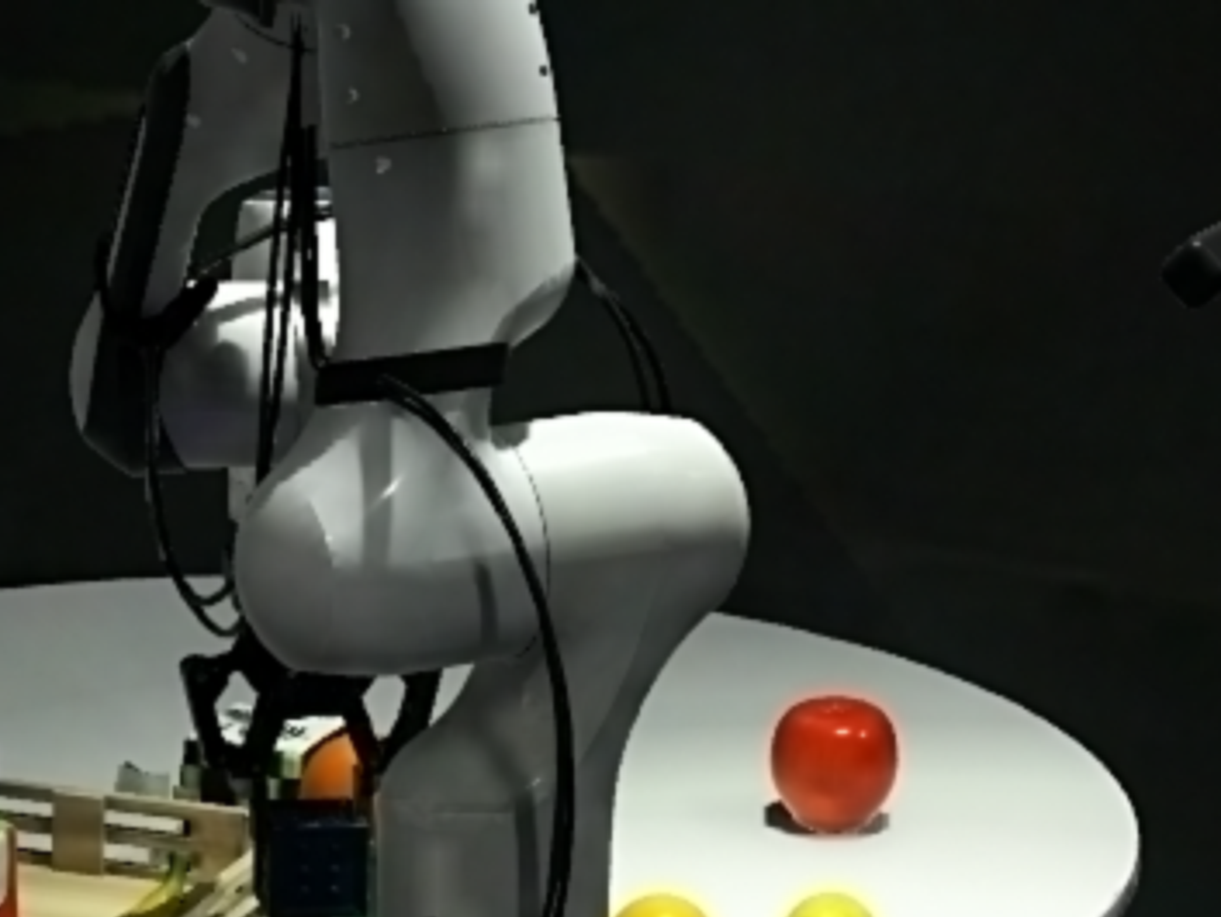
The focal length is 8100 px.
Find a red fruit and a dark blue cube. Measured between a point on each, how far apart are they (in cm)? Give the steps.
Red fruit: pixel (818, 769), depth ≈ 475.2 cm
Dark blue cube: pixel (316, 884), depth ≈ 434.8 cm
Gap across the image ≈ 30.6 cm
Depth gap = 475.2 − 434.8 = 40.4 cm
Straight-line distance = √(gap across the image² + depth gap²) = √(30.6² + 40.4²) = 50.7 cm
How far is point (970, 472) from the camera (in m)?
5.374
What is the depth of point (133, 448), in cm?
416.5
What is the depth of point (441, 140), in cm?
374.5
